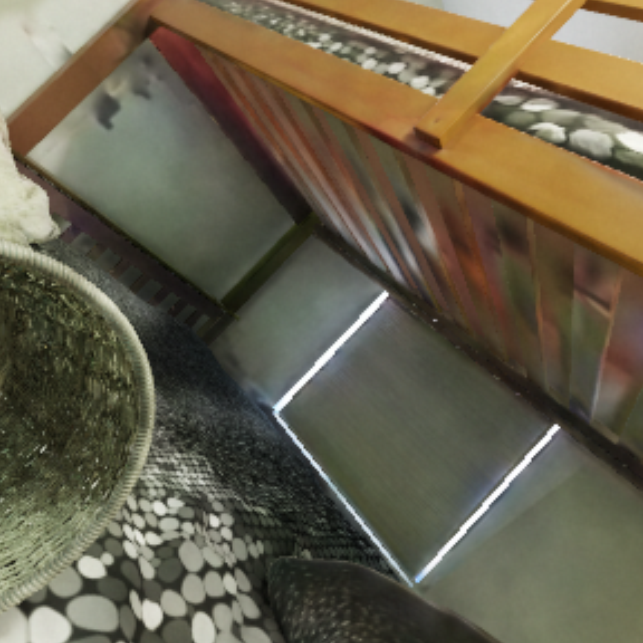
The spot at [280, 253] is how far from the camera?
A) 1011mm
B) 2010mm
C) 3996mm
B
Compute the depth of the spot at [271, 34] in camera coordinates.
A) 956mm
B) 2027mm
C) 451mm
A
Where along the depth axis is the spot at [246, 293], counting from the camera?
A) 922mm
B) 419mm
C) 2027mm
C
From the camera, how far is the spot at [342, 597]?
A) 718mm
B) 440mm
A
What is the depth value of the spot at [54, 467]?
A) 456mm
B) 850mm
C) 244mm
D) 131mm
A
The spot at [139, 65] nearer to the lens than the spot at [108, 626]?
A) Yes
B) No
B
